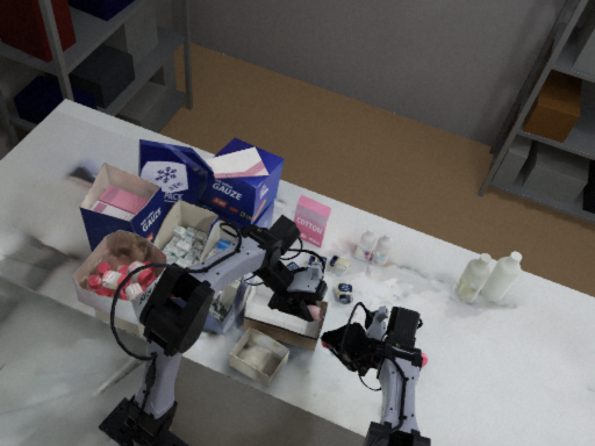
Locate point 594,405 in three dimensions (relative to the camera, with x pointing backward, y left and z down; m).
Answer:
(-1.430, -0.710, 0.438)

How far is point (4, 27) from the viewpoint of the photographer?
2.396m

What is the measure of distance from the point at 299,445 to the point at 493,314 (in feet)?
2.147

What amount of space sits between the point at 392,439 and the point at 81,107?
144.1 centimetres

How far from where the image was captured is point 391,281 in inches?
62.48

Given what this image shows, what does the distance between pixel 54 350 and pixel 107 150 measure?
2.015 feet

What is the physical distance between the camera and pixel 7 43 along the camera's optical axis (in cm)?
246.2

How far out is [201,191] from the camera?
1416 millimetres

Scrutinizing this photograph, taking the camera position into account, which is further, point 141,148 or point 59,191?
point 59,191

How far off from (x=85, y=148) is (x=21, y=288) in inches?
18.06

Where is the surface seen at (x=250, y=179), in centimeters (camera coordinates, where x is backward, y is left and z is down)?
(-136.6, 10.8, -10.0)

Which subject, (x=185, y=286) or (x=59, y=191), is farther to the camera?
(x=59, y=191)

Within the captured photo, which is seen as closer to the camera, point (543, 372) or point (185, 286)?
point (185, 286)

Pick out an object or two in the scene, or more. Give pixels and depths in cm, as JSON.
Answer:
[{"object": "small beige carton", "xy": [270, 358], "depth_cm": 140.9}, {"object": "blue carton", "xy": [98, 223], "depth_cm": 136.8}]

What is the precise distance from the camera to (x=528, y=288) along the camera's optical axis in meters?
1.622

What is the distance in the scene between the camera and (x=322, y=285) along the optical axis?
1228 millimetres

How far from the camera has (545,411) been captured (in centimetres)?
140.7

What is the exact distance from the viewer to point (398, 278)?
1596 mm
